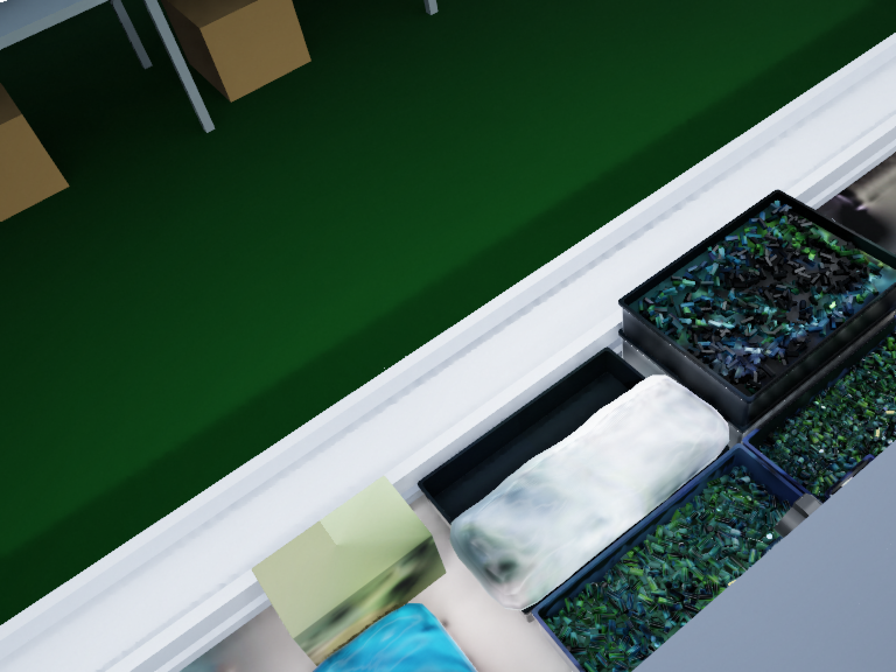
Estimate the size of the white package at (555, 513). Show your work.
Physical size ≈ 42.8 cm
Opposite edges: (475, 577), (700, 399)
Size in the image = √((700 − 475)² + (577 − 399)²) = 287 px
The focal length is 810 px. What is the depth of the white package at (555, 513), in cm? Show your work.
Depth = focal length × physical size ÷ size in the image = 810 × 42.8 ÷ 287 = 120.8 cm
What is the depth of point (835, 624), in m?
0.224
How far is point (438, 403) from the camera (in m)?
1.418
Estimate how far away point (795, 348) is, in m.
1.233
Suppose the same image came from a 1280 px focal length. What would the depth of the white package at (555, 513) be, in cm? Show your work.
Depth = focal length × physical size ÷ size in the image = 1280 × 42.8 ÷ 287 = 190.9 cm
